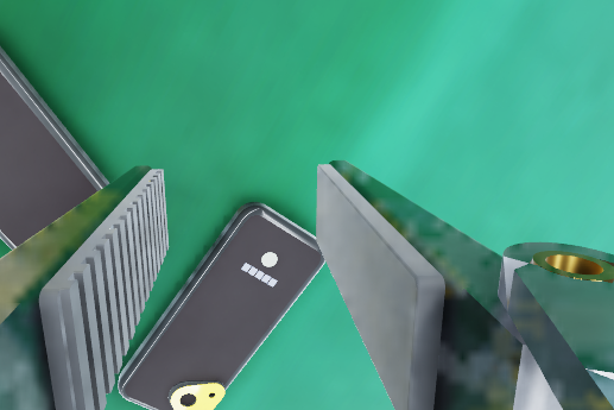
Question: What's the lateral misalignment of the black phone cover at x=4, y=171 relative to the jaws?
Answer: Left: 9.0 cm

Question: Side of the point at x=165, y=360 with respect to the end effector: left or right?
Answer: Left

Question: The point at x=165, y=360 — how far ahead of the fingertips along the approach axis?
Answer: Roughly 7.2 cm

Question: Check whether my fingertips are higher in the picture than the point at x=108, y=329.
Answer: Yes

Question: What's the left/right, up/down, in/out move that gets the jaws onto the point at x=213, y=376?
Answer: Left: 1.3 cm, down: 10.7 cm, forward: 7.5 cm

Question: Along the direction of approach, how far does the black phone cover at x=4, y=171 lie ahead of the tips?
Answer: Roughly 6.0 cm

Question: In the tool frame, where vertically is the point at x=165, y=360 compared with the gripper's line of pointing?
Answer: Down: 9.6 cm

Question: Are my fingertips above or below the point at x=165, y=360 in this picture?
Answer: Above

